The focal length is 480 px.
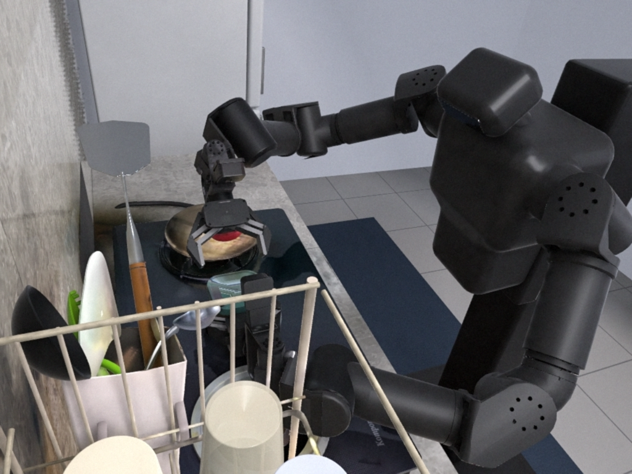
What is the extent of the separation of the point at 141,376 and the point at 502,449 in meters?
0.469

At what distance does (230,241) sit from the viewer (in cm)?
108.0

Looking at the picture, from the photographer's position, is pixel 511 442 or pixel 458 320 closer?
pixel 511 442

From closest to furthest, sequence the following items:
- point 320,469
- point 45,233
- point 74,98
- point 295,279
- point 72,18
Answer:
point 320,469, point 45,233, point 295,279, point 74,98, point 72,18

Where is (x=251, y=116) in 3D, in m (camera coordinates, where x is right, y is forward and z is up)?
(-0.122, 0.916, 0.229)

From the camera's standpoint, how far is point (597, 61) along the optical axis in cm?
91.1

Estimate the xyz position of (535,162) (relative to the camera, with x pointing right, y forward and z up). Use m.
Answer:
(0.346, 0.762, 0.118)

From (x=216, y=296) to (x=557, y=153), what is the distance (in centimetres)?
61.5

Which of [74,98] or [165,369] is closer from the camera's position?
[165,369]

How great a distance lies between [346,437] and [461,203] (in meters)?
0.472

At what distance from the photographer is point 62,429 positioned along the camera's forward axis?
551 mm

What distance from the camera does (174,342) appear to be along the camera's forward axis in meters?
0.454

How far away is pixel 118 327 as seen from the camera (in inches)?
18.25

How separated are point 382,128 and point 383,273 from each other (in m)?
1.553

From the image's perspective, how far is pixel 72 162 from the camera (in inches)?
41.76

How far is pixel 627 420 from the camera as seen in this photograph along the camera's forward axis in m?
1.963

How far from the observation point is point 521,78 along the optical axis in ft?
2.393
